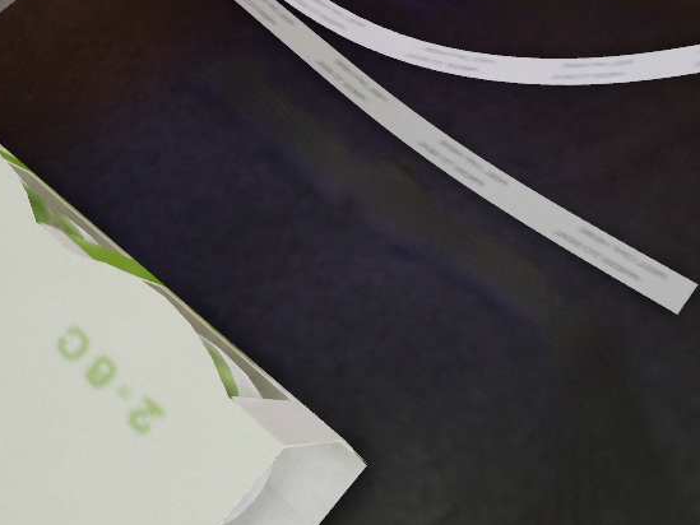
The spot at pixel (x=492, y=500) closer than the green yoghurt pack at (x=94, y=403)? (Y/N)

N

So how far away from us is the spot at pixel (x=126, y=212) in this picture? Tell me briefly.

26.3 cm, roughly.

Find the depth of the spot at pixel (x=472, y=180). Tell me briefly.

It's 25.4 cm away.

